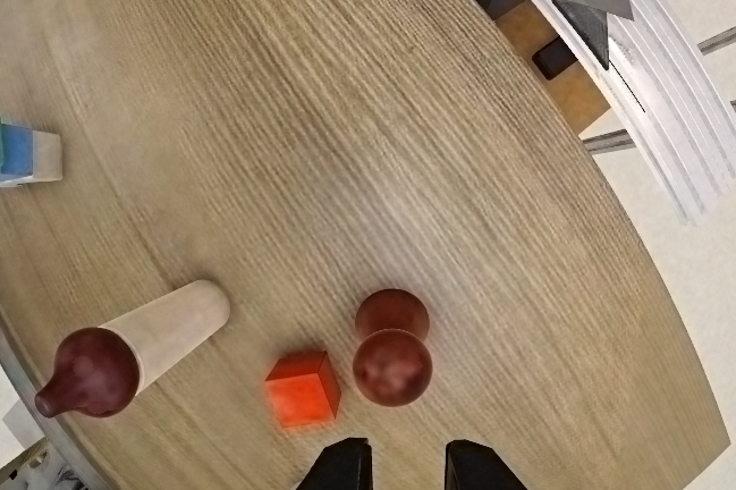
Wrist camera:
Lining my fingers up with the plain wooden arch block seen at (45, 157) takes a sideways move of 0.22 meters to the left.
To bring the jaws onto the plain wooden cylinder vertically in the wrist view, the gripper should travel 0.02 meters up.
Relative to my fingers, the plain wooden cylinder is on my left.
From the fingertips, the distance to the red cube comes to 0.10 meters.
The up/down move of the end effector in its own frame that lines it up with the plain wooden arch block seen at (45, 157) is 0.09 meters up.
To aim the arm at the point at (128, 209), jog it 0.16 meters to the left and 0.06 meters up.
